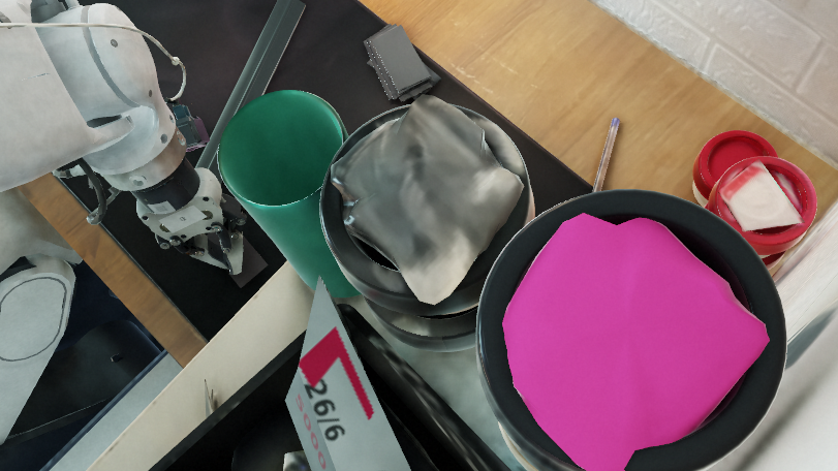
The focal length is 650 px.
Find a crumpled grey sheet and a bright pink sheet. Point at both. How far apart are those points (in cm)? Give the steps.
Crumpled grey sheet: at (441, 206), depth ≈ 22.1 cm
Bright pink sheet: at (638, 328), depth ≈ 15.5 cm
Difference across the image ≈ 6.4 cm
Depth difference = 22.1 - 15.5 = 6.6 cm
Total distance = √(difference across the image² + depth difference²) = √(6.4² + 6.6²) = 9.2 cm
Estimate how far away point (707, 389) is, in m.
0.151
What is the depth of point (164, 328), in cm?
70.7
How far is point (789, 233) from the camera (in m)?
0.491
